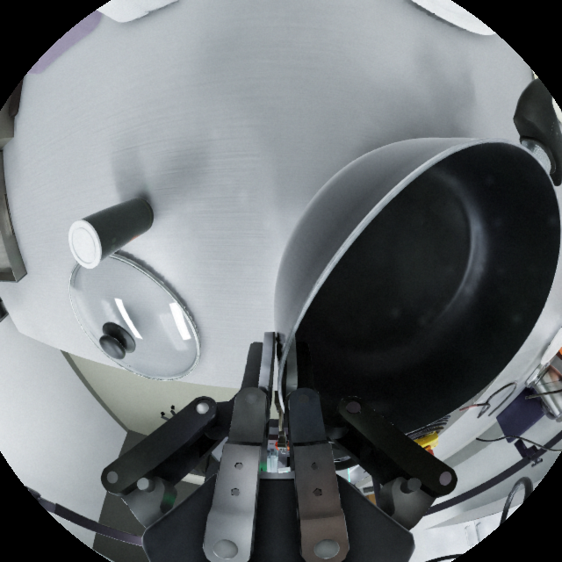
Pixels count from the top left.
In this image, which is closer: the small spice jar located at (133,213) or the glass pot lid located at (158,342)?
The small spice jar.
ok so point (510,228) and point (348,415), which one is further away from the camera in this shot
Point (510,228).
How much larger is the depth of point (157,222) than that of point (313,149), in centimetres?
3.4 cm.
